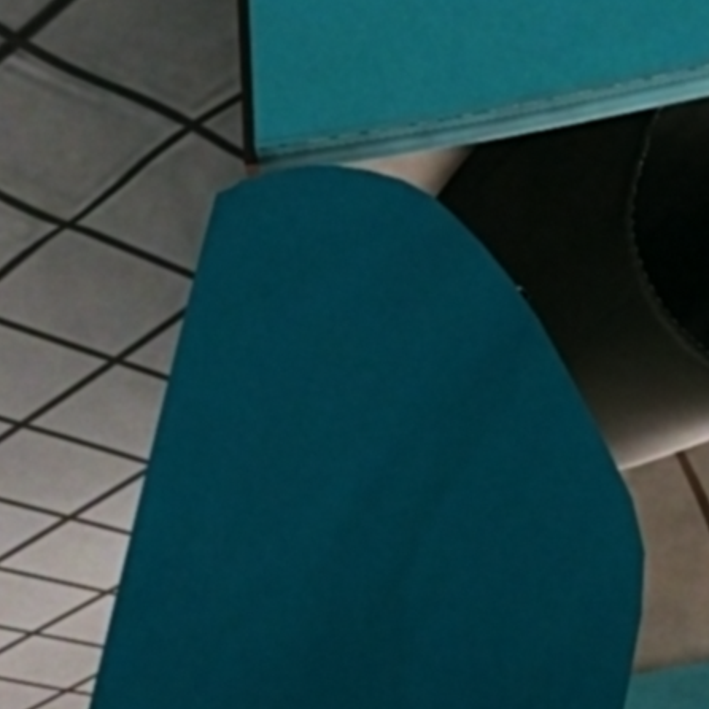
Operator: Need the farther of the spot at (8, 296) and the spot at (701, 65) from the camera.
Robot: the spot at (8, 296)
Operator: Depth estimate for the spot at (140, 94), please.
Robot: 0.314 m
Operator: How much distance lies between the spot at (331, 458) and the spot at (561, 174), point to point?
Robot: 0.175 m
